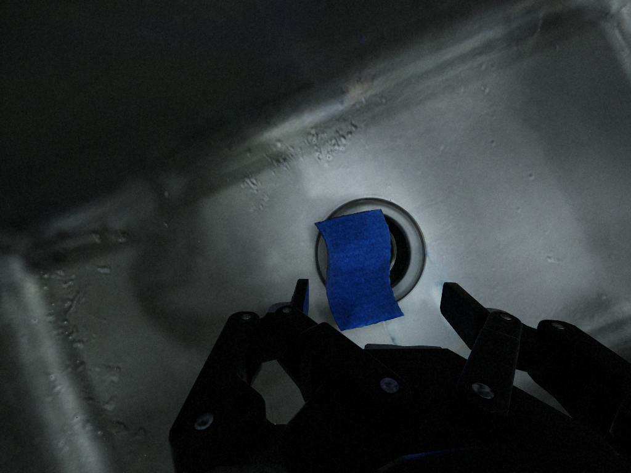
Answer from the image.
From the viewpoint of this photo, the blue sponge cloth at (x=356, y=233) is 242 mm away.
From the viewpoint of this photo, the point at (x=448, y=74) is 251 mm away.
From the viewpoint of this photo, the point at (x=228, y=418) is 63 mm away.
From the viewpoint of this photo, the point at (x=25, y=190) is 223 mm away.
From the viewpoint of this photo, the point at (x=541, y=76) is 251 mm away.
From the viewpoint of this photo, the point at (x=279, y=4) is 161 mm away.
